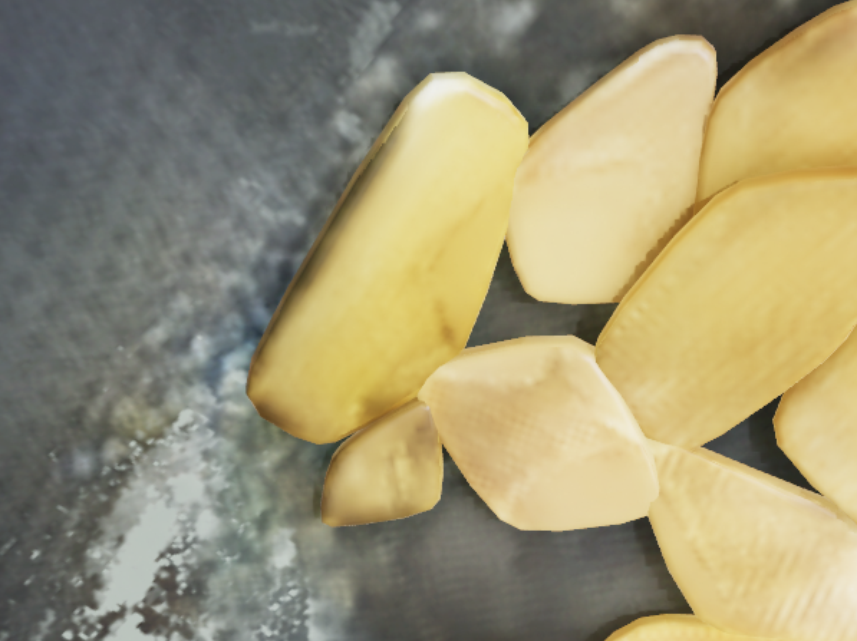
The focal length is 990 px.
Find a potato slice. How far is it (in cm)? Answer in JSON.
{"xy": [750, 286], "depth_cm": 15.7}
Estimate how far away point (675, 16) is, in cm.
15.0
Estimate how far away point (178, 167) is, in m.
0.156
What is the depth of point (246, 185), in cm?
16.1
